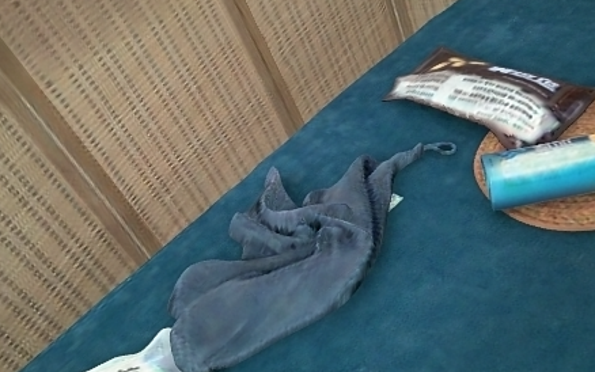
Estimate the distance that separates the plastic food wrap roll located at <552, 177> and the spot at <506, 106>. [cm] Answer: about 10.7 centimetres
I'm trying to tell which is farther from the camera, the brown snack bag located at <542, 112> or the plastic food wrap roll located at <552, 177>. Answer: the brown snack bag
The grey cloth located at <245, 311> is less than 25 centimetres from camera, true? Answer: no
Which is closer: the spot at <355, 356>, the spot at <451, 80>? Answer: the spot at <355, 356>
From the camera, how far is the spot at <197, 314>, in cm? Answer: about 47.7 centimetres
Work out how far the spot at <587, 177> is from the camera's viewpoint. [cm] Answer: about 41.9 centimetres
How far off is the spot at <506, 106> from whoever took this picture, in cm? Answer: about 51.1 centimetres
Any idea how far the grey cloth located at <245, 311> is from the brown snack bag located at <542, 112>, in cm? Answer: about 29.8 centimetres
